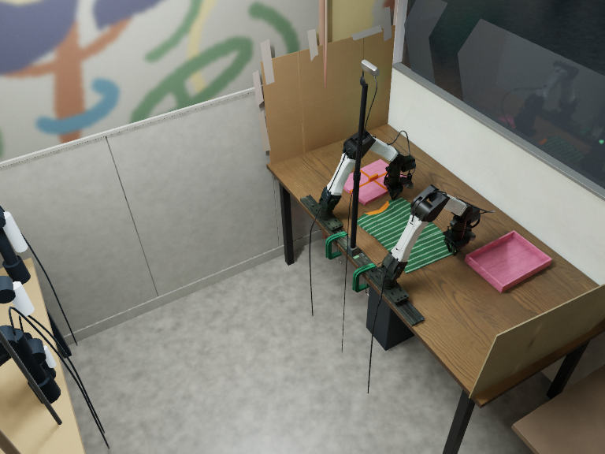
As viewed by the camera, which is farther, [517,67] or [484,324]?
[517,67]

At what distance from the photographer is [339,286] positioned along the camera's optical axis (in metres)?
3.289

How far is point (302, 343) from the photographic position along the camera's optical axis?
117.92 inches

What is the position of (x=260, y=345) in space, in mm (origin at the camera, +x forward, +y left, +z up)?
(2992, 233, -655)

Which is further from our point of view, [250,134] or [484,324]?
[250,134]

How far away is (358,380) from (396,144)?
131.6 cm

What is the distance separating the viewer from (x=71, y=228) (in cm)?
260.9

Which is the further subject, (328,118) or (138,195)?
(328,118)

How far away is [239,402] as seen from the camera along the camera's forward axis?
108.03 inches

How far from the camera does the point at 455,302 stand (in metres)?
2.234

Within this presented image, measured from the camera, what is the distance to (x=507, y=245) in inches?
96.75

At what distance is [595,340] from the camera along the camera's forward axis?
2.406 meters

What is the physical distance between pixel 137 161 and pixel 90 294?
2.721 ft

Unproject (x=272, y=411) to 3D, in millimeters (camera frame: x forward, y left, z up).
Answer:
(2700, 147, -921)

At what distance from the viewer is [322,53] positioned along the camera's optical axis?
107.04 inches

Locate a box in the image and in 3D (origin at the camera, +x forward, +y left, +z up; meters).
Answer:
(506,258), at (2.397, -0.904, -0.141)

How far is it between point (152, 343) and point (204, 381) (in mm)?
406

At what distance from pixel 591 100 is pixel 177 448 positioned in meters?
2.335
